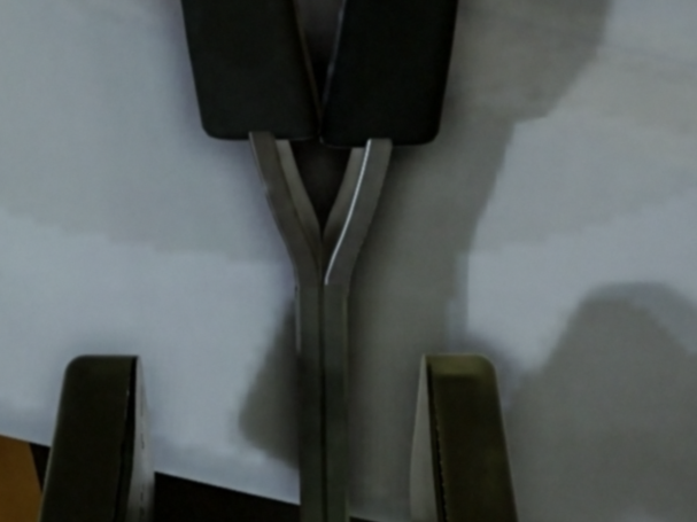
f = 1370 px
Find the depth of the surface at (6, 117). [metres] 0.149 meters
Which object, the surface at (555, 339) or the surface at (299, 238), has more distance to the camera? The surface at (555, 339)
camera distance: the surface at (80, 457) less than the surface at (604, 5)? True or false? True
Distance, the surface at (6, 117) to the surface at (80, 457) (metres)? 0.048 meters
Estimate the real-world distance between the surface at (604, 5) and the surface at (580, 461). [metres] 0.052 meters
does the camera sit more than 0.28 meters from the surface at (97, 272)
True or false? False
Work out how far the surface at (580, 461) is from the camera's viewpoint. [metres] 0.161 meters
